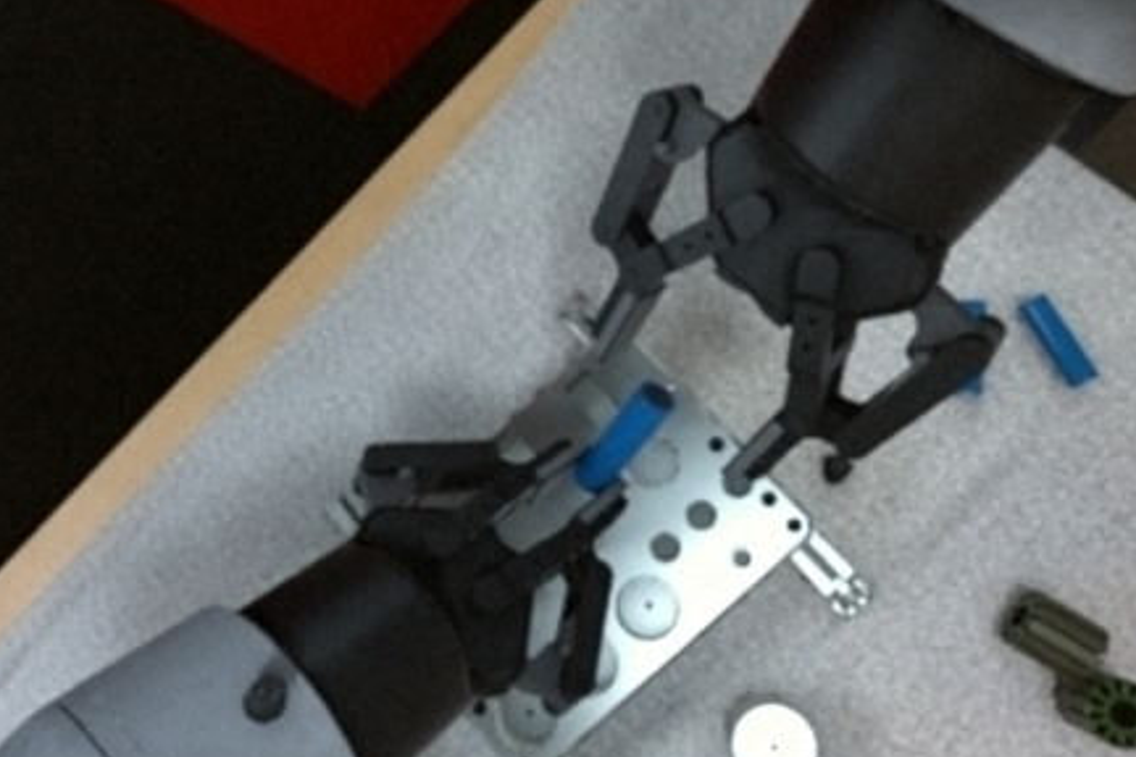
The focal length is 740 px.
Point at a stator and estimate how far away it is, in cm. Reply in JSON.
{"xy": [1087, 711], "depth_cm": 42.7}
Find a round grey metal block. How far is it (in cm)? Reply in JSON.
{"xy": [784, 747], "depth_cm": 45.9}
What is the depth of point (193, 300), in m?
1.033
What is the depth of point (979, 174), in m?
0.187
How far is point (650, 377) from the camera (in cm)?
47.4
